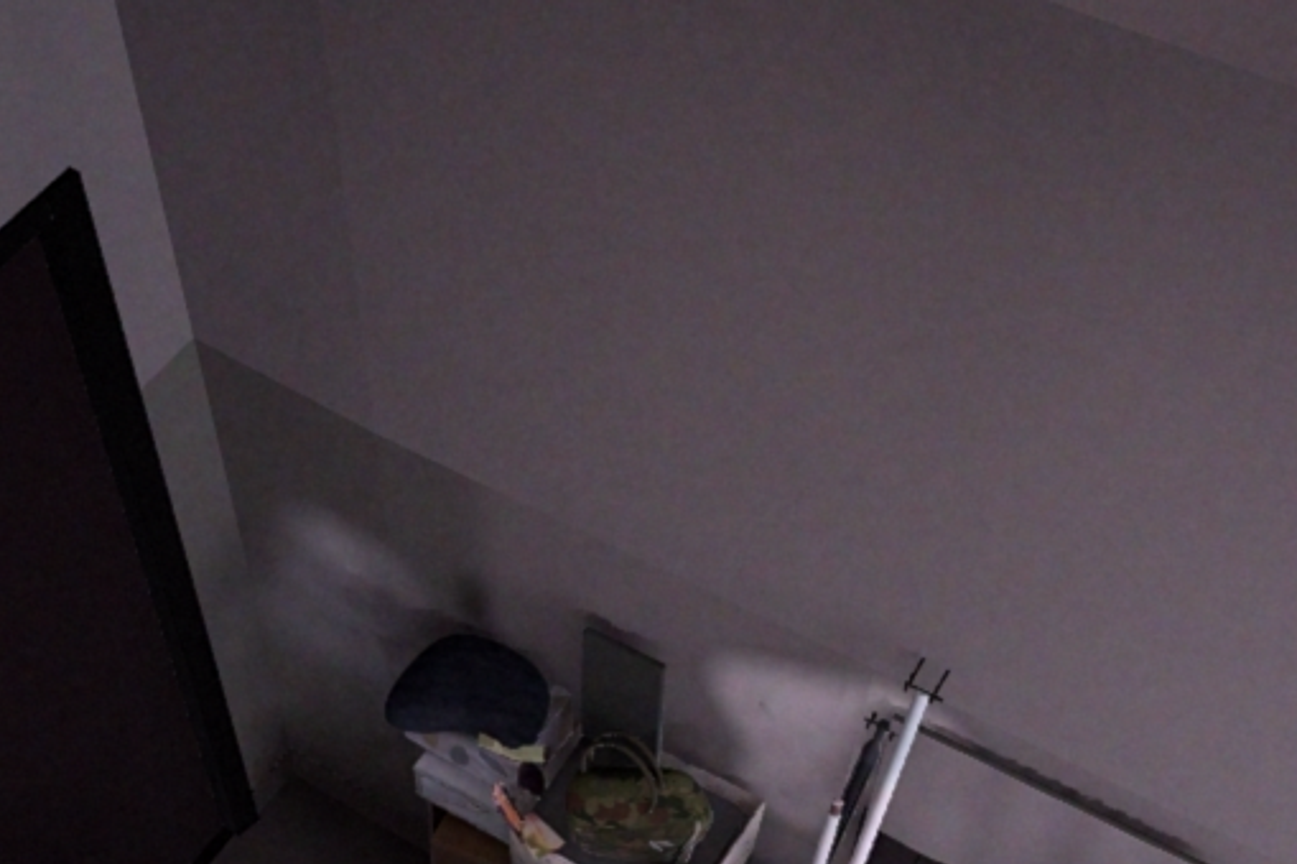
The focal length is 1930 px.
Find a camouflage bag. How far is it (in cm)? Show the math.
Pixel: (617, 827)
Endpoints: (577, 772), (692, 849)
Size in pixels = √((692 − 577)² + (849 − 772)²) = 138 px
Actual size ≈ 25.6 cm
Depth = focal length × actual size ÷ size in pixels = 1930 × 25.6 ÷ 138 = 358.0 cm
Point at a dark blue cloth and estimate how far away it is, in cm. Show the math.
Pixel: (485, 697)
Endpoints: (400, 676), (550, 701)
Size in pixels = √((550 − 400)² + (701 − 676)²) = 152 px
Actual size ≈ 28.3 cm
Depth = focal length × actual size ÷ size in pixels = 1930 × 28.3 ÷ 152 = 359.3 cm
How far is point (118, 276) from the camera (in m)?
3.216
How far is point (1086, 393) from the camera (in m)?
2.391
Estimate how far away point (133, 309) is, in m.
3.297
